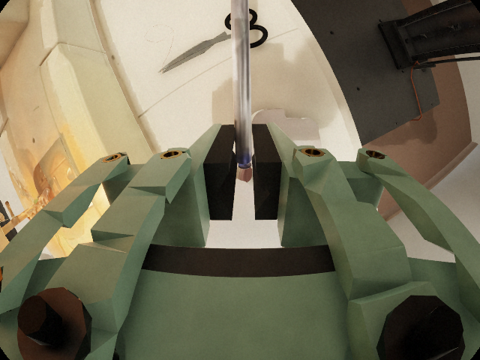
shift to point the gripper at the scissors at pixel [178, 61]: Left: 64 millimetres, up: 54 millimetres
distance camera to the scissors at pixel [178, 61]: 163 millimetres
